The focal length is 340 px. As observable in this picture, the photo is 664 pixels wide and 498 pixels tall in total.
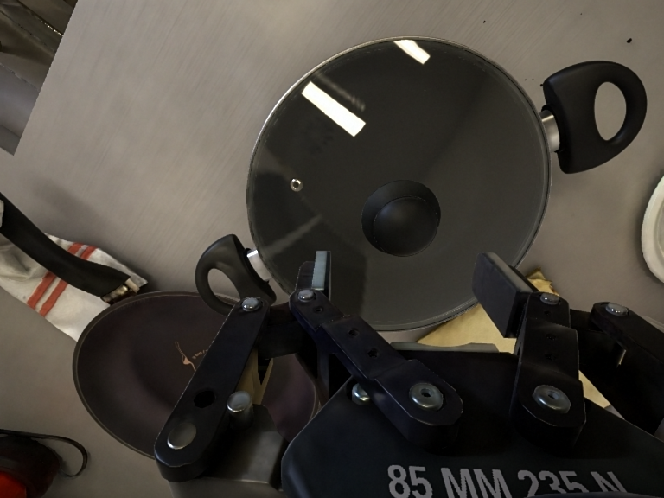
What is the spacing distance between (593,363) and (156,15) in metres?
0.415

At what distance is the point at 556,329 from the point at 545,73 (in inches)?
13.67

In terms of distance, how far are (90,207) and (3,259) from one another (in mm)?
95

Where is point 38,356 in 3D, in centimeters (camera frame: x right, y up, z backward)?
(-42.4, -15.6, -48.7)

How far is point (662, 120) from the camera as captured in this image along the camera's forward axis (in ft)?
1.164

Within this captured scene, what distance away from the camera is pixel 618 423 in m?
0.075

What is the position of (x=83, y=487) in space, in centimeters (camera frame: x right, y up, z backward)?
(-45.2, -43.3, -61.2)

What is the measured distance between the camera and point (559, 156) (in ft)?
0.919

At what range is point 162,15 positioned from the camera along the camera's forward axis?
0.317 m

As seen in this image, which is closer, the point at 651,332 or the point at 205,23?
the point at 651,332

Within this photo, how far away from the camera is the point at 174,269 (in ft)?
1.404

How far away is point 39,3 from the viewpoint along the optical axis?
2.779 ft

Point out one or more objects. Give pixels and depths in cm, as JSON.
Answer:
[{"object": "black pot", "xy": [569, 83], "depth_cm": 24.4}]

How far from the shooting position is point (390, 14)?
1.038 feet

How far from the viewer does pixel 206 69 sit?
335 millimetres

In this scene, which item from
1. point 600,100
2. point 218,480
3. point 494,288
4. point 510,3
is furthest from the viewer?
point 600,100

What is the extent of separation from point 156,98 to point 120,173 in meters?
0.096

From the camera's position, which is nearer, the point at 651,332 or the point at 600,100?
the point at 651,332
